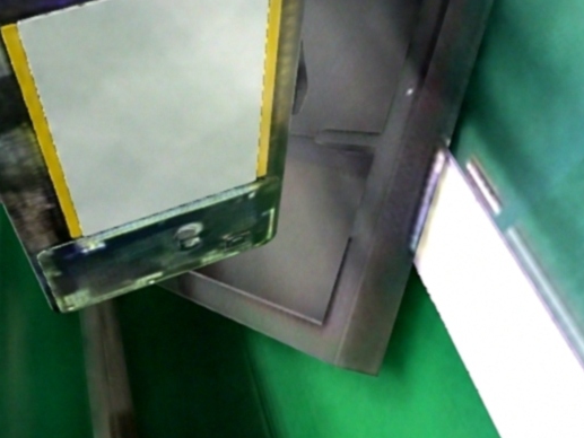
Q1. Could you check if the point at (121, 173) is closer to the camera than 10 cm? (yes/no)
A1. no

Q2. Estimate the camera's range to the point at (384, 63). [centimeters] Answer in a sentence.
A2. It's 43.2 cm away.

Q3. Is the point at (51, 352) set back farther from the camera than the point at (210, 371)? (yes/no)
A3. yes

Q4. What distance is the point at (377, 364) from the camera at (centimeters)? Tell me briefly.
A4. About 39.5 cm.

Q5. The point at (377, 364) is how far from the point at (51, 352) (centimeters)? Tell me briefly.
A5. About 36.4 cm, straight-line.

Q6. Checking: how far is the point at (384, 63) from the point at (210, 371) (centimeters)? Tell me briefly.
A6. Looks like 24.1 cm.

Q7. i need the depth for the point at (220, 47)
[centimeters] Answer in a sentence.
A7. I'd estimate 18.9 cm.

